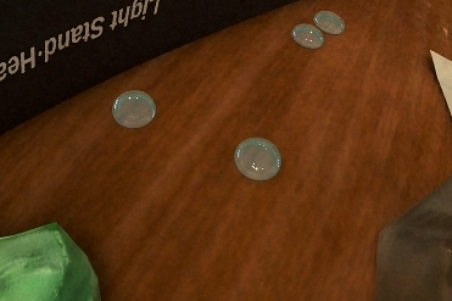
To grasp the glass pebble at [261, 151], the gripper must open about 0.018 m.
The camera's distance to the glass pebble at [261, 151] comes out to 0.132 m.
